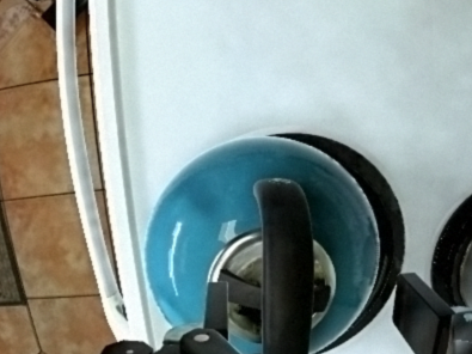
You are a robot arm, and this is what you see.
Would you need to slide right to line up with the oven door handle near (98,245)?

No.

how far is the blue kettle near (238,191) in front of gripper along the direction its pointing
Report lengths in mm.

147 millimeters.

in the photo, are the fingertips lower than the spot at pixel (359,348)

No.

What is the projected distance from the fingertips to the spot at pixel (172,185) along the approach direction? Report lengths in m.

0.179 meters.

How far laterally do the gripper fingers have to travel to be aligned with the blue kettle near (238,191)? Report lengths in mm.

23 millimeters left.

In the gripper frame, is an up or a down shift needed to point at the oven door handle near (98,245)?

Down.

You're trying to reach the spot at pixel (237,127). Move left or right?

Left.

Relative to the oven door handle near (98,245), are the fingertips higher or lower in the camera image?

Lower.

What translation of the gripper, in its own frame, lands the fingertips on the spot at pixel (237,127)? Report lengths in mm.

20 millimeters left; 44 millimeters up; 253 millimeters forward.

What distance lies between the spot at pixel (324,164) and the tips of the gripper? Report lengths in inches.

7.0 inches.

